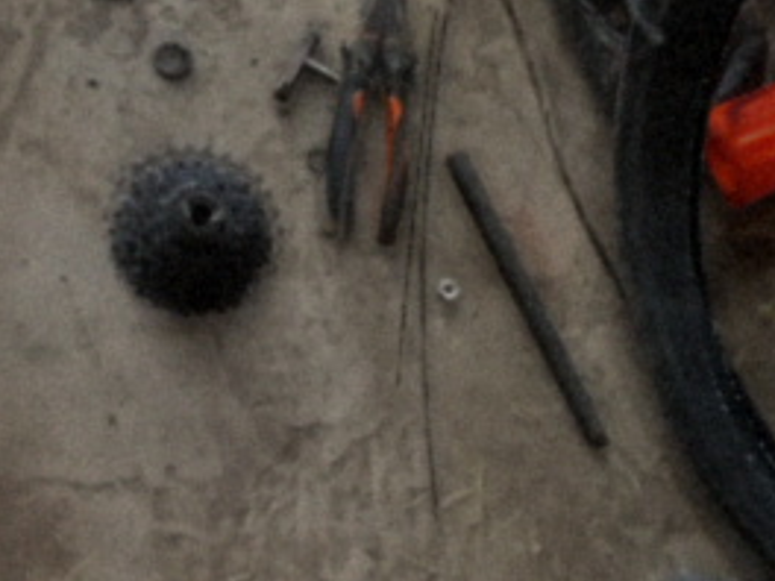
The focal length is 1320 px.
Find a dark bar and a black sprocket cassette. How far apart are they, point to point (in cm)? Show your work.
Dark bar: pixel (521, 291), depth ≈ 90.3 cm
Black sprocket cassette: pixel (198, 215), depth ≈ 82.3 cm
Gap across the image ≈ 20.8 cm
Depth gap = 90.3 - 82.3 = 8.0 cm
Total distance = √(gap across the image² + depth gap²) = √(20.8² + 8.0²) = 22.3 cm
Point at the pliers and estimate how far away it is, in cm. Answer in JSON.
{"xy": [371, 57], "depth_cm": 89.7}
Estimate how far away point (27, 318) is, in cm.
82.7
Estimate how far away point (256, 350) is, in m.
0.864
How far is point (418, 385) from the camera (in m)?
0.892
